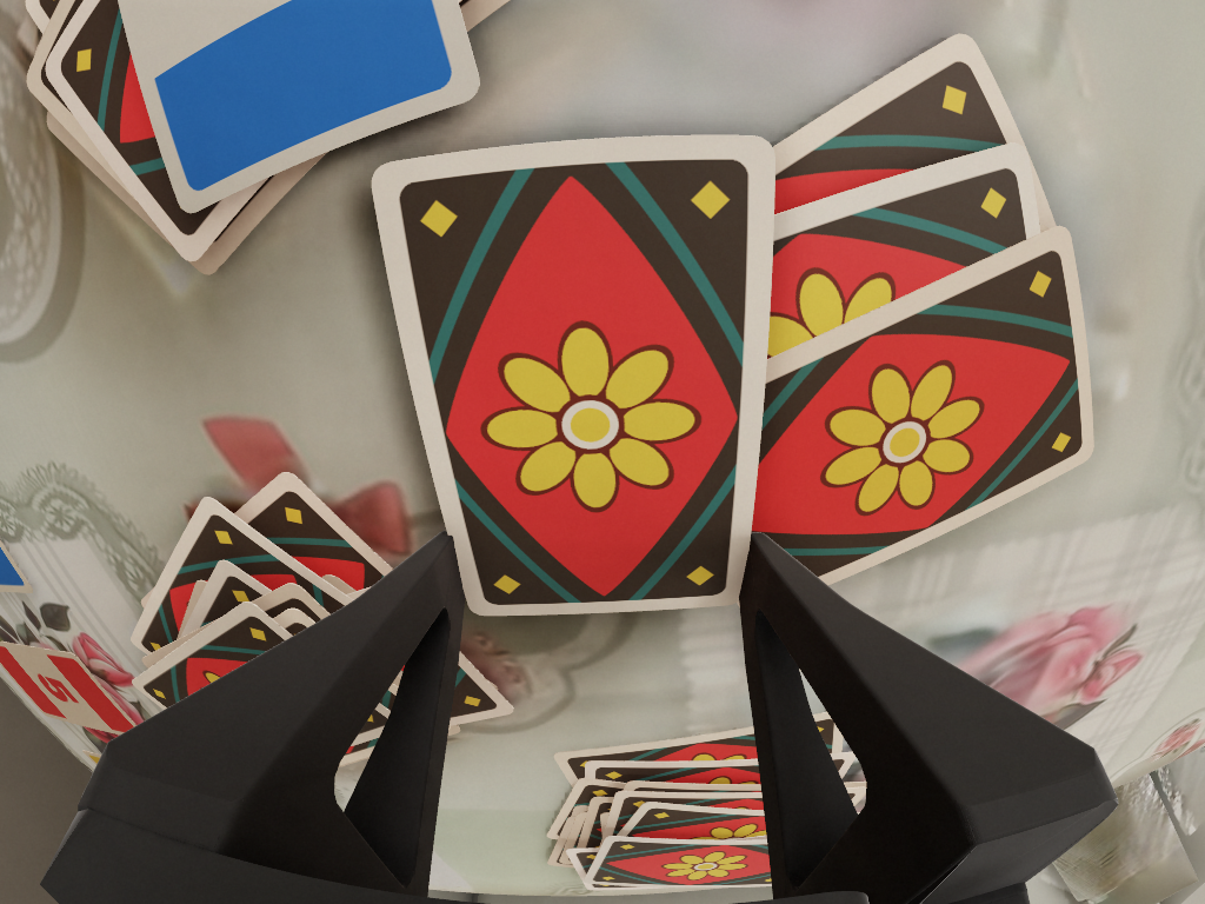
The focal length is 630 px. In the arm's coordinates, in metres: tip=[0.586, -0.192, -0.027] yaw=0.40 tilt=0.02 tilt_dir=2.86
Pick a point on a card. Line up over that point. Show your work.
Card: at (91, 704)
Where the gripper would land: (603, 531)
Gap right in the picture: about -0.209 m
Gap up in the picture: about -0.106 m
Picture right, in the arm's axes = (cos(yaw), sin(yaw)) = (cos(0.40), sin(0.40)) = (0.921, 0.389)
Picture up, in the arm's axes = (-sin(yaw), cos(yaw)) = (-0.389, 0.921)
Move = gap right * picture right + gap up * picture up = -0.209 * (0.921, 0.389) + (-0.106) * (-0.389, 0.921) = (-0.151, -0.179) m
Goal = tip + move = (0.586, -0.192) + (-0.151, -0.179) = (0.435, -0.371) m
Length of the move = sqrt((-0.151)^2 + (-0.179)^2) = 0.234 m
Lined up already (within 0.02 m)? 0.234 >= 0.02, so no
